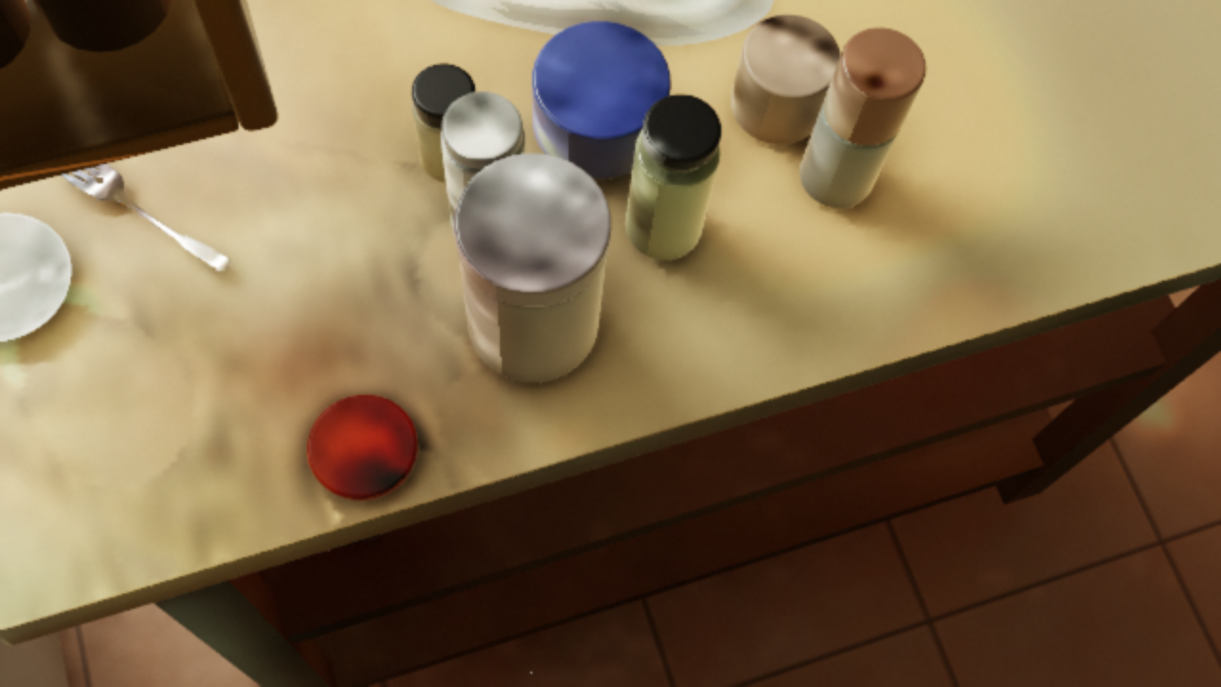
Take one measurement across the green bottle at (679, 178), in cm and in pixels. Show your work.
Real span ≈ 5.3 cm
Edge pixels: (633, 169), (713, 185)
Apparent span = √((713 - 633)² + (185 - 169)²) = 82 px
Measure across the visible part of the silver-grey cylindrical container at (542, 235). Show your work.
Real span ≈ 8.6 cm
Edge pixels: (461, 268), (604, 268)
Apparent span = 604 - 461 = 143 px
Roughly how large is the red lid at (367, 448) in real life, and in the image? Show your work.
Real span ≈ 7.3 cm
Edge pixels: (307, 448), (417, 448)
Apparent span = 417 - 307 = 110 px
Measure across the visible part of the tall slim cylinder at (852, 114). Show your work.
Real span ≈ 5.5 cm
Edge pixels: (822, 103), (898, 133)
Apparent span = √((898 - 822)² + (133 - 103)²) = 82 px
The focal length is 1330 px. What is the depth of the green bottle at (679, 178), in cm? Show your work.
Distance = focal length · real span / apparent span = 1330 · 5.3 / 82 = 86.0 cm
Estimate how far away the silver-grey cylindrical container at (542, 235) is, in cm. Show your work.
Distance = focal length · real span / apparent span = 1330 · 8.6 / 143 = 80.0 cm
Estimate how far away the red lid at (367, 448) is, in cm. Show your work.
Distance = focal length · real span / apparent span = 1330 · 7.3 / 110 = 88.3 cm
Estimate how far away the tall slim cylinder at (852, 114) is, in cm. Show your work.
Distance = focal length · real span / apparent span = 1330 · 5.5 / 82 = 89.2 cm
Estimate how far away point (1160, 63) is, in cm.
105.2
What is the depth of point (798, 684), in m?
1.750
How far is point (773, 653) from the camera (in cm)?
176.4
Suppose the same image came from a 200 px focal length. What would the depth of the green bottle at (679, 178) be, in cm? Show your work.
Distance = focal length · real span / apparent span = 200 · 5.3 / 82 = 12.9 cm
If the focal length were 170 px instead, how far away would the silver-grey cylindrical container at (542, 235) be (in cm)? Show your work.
Distance = focal length · real span / apparent span = 170 · 8.6 / 143 = 10.2 cm
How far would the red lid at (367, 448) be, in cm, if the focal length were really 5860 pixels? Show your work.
Distance = focal length · real span / apparent span = 5860 · 7.3 / 110 = 388.9 cm
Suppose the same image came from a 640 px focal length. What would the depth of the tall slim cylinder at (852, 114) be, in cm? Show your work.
Distance = focal length · real span / apparent span = 640 · 5.5 / 82 = 42.9 cm
